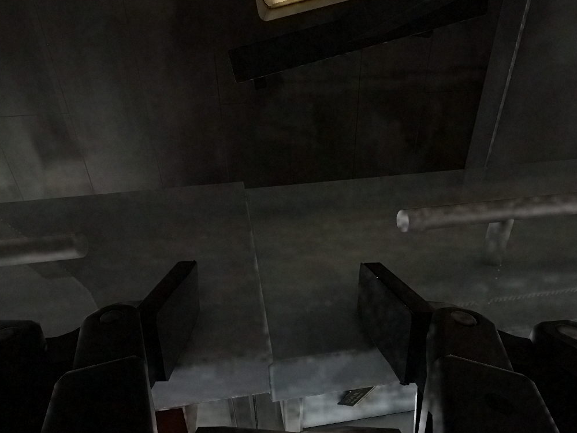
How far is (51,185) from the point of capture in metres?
0.773

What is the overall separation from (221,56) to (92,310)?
0.793 meters

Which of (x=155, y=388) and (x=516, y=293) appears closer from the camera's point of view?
(x=155, y=388)

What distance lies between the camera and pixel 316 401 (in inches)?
14.56

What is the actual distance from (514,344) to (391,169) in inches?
37.32

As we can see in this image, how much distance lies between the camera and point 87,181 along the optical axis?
789 mm

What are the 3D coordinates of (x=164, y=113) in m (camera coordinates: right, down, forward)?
(-0.340, -0.275, 0.773)

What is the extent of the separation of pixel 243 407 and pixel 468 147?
1.026 m

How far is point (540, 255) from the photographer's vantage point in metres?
0.149

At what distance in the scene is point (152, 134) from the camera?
2.569 ft

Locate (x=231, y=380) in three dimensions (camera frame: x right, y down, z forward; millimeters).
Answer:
(-19, 53, 87)

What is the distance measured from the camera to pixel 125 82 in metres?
0.731

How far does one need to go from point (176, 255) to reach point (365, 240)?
0.109 metres

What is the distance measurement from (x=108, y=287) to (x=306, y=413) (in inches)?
14.25

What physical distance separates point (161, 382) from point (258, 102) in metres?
0.815

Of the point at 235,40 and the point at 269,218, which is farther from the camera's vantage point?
the point at 235,40

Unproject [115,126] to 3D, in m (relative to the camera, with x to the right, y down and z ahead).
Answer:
(-0.472, -0.240, 0.759)

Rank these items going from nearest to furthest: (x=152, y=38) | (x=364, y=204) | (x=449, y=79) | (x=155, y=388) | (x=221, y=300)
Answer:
(x=155, y=388)
(x=221, y=300)
(x=364, y=204)
(x=152, y=38)
(x=449, y=79)

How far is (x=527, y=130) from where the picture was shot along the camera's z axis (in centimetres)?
80.6

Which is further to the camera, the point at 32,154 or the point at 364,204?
the point at 32,154

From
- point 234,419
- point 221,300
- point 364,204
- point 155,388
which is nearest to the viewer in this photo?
point 155,388

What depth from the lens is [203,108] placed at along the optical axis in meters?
0.788

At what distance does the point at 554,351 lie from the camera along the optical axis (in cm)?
5.7
